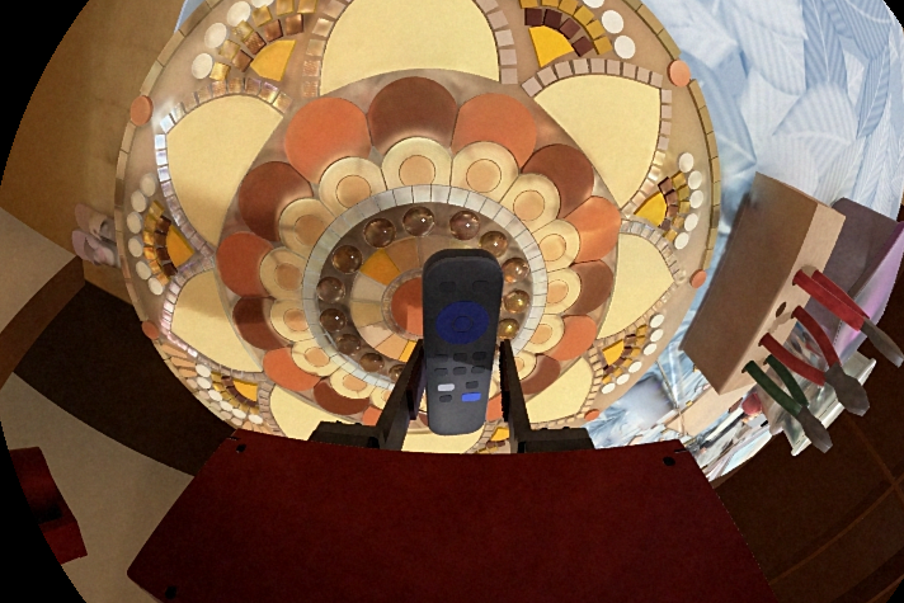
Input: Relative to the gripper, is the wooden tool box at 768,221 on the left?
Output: No.
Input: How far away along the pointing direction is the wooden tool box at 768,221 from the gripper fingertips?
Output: Approximately 0.049 m.
